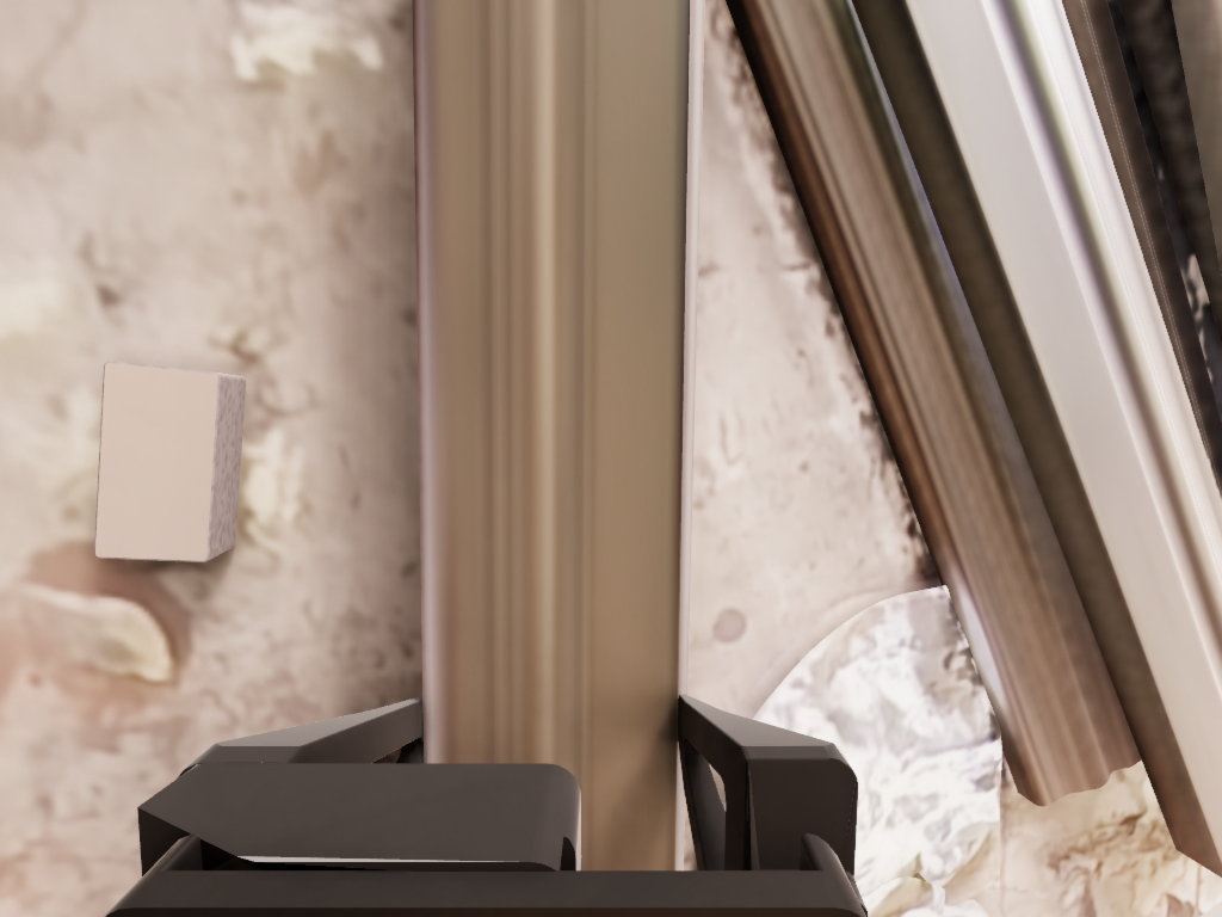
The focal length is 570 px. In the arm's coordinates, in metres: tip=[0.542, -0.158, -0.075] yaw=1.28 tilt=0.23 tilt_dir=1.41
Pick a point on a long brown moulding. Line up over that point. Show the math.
Long brown moulding: pixel (958, 428)
Where the gripper would land: (556, 707)
Gap right in the image ≈ 0.170 m
Gap up in the image ≈ 0.087 m
Image right, in the arm's axes = (cos(yaw), sin(yaw)) = (cos(1.28), sin(1.28)) = (0.287, 0.958)
Image up, in the arm's axes = (-sin(yaw), cos(yaw)) = (-0.958, 0.287)
Move = gap right × image right + gap up × image up = 0.170 × (0.287, 0.958) + 0.087 × (-0.958, 0.287) = (-0.035, 0.188) m
New position = tip + move = (0.542, -0.158) + (-0.035, 0.188) = (0.507, 0.030) m
Distance to move = √((-0.035)² + 0.188²) = 0.191 m
Lined up to begin with (within 0.02 m)? 0.191 ≥ 0.02, so no
